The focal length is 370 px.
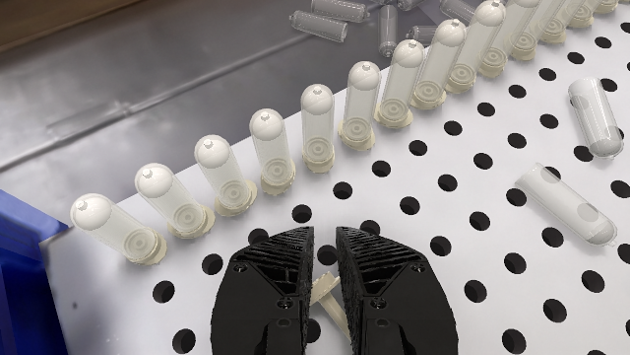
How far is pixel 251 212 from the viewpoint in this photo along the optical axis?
0.619 feet

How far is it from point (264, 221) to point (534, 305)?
0.130 meters

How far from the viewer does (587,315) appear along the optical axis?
0.165 metres

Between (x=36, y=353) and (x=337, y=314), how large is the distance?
151 millimetres

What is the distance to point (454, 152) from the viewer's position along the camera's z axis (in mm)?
202

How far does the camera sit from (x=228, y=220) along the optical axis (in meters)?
0.187

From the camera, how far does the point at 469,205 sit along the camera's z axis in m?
0.189

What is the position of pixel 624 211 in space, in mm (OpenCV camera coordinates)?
(154, 17, 186)

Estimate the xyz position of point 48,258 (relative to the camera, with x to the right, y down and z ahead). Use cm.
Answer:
(-12.8, 3.9, 18.0)

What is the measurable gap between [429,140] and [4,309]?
0.209 metres

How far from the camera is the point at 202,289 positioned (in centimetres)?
17.2

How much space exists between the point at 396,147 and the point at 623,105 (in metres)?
0.135

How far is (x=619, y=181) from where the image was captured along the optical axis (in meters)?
0.195

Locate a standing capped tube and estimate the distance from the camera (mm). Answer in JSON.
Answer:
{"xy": [444, 49], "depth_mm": 176}

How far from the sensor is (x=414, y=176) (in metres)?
0.196

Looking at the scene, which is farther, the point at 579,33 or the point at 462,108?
the point at 579,33

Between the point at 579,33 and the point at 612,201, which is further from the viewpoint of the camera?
the point at 579,33
